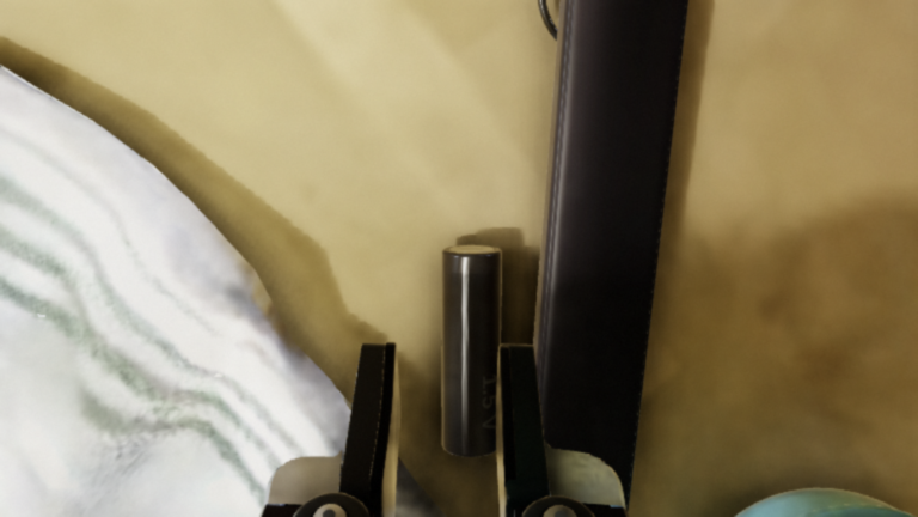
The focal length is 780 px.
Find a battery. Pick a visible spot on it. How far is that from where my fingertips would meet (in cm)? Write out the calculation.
Where the fingertips would meet: pixel (448, 381), depth ~ 15.7 cm
Battery: pixel (460, 316), depth ~ 17.9 cm
Ahead = object depth - fingertip depth = 17.9 - 15.7 = 2.2 cm
Right of the fingertips ~ 0.3 cm
Down from the fingertips ~ -1.1 cm
Distance = sqrt(ahead**2 + right**2 + down**2) = sqrt(2.2**2 + 0.3**2 + (-1.1)**2) = 2.5 cm
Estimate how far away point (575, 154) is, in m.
0.168
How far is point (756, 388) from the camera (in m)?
0.203
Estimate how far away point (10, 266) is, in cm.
17.6
